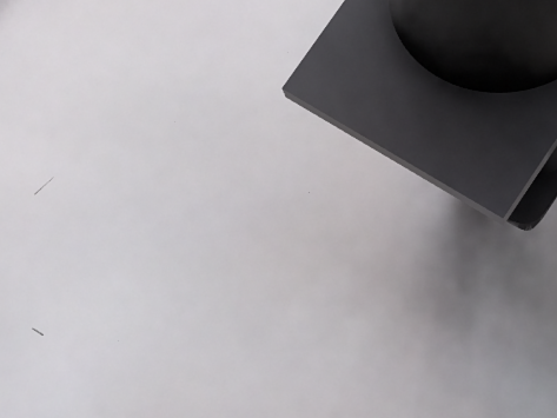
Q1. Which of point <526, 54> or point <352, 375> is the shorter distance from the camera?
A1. Point <526, 54>

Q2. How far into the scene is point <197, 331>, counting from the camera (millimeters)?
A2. Approx. 395 mm

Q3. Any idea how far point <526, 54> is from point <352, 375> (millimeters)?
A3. Approx. 143 mm

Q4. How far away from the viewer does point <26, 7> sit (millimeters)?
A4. Approx. 448 mm

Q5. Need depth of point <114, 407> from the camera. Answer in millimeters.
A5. Approx. 392 mm

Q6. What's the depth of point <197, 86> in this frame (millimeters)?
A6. Approx. 424 mm

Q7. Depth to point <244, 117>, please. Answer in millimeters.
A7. Approx. 416 mm

